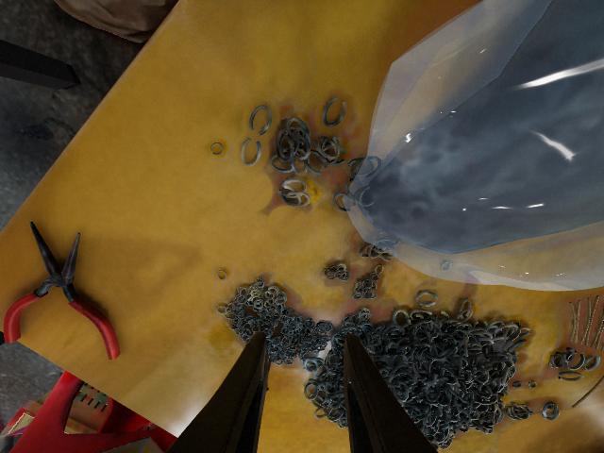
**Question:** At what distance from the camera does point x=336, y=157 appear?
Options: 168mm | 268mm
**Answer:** 168mm

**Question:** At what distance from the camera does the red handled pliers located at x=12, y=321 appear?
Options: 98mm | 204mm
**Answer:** 204mm

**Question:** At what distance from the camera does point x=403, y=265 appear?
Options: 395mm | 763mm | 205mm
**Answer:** 205mm

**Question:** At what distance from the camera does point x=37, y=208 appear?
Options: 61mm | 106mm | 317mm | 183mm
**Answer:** 183mm

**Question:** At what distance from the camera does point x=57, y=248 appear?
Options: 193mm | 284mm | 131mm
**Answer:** 193mm

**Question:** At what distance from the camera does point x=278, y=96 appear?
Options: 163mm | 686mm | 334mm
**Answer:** 163mm

